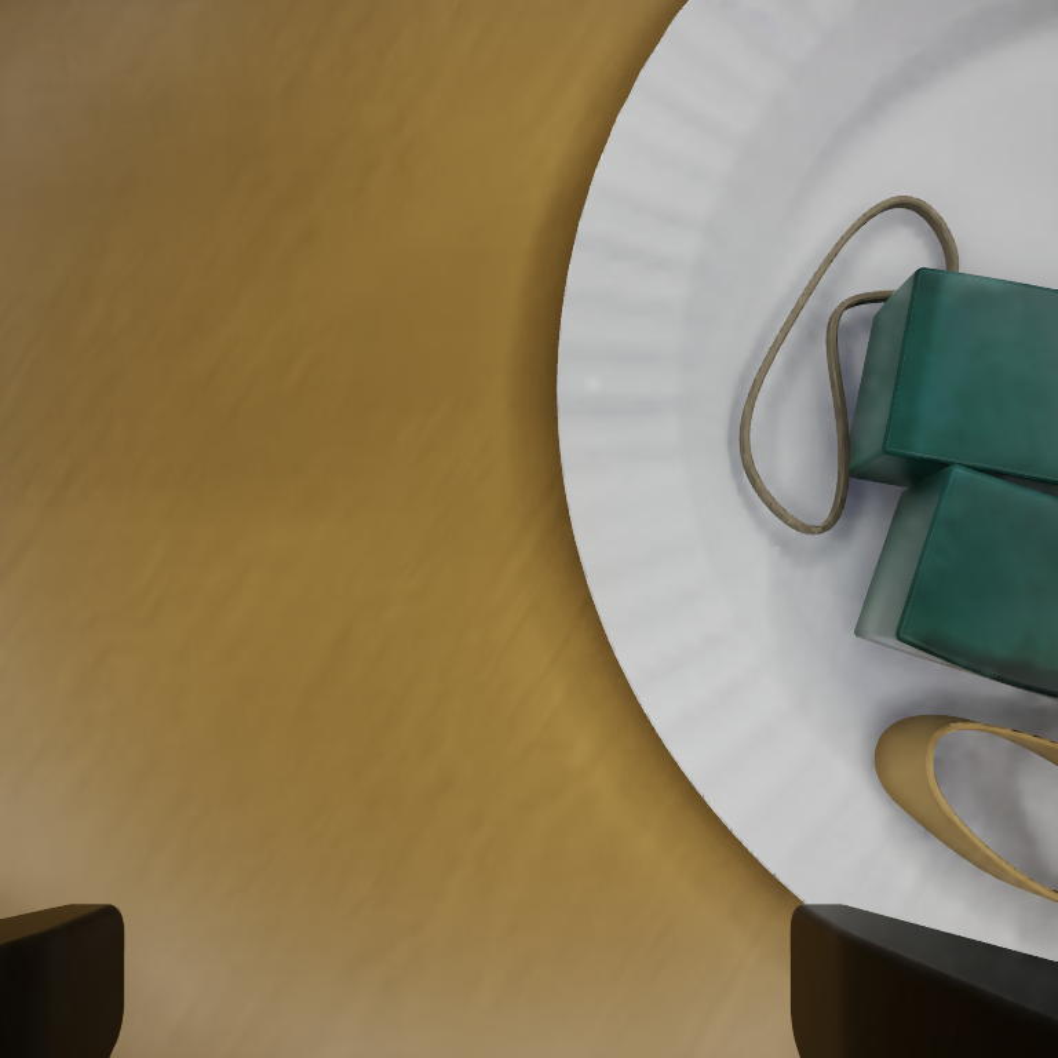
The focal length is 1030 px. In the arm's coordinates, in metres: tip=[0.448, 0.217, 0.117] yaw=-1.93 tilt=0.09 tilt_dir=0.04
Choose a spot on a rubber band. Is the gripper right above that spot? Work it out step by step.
Rubber band: at (915, 763)
Going straight down, the gripper lands at: (516, 786)
Error right in the picture ≈ 0.066 m
Error up in the picture ≈ 0.008 m
Picture right, in the arm's axes = (cos(yaw), sin(yaw)) = (cos(-1.93), sin(-1.93)) = (-0.352, -0.936)
Picture up, in the arm's axes = (-sin(yaw), cos(yaw)) = (0.936, -0.352)
Move = error right * picture right + error up * picture up = 0.066 * (-0.352, -0.936) + 0.008 * (0.936, -0.352) = (-0.016, -0.065) m
Target = tip + move = (0.448, 0.217) + (-0.016, -0.065) = (0.432, 0.152) m
Distance to move = sqrt((-0.016)^2 + (-0.065)^2) = 0.067 m
Lined up (within 0.02 m)? 0.067 >= 0.02, so no
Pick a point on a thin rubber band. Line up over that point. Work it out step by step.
Thin rubber band: at (944, 230)
Going straight down, the gripper lands at: (516, 786)
Error right in the picture ≈ 0.078 m
Error up in the picture ≈ 0.101 m
Picture right, in the arm's axes = (cos(yaw), sin(yaw)) = (cos(-1.93), sin(-1.93)) = (-0.352, -0.936)
Picture up, in the arm's axes = (-sin(yaw), cos(yaw)) = (0.936, -0.352)
Move = error right * picture right + error up * picture up = 0.078 * (-0.352, -0.936) + 0.101 * (0.936, -0.352) = (0.067, -0.109) m
Target = tip + move = (0.448, 0.217) + (0.067, -0.109) = (0.515, 0.108) m
Distance to move = sqrt(0.067^2 + (-0.109)^2) = 0.128 m
Lined up to begin with (within 0.02 m)? 0.128 >= 0.02, so no
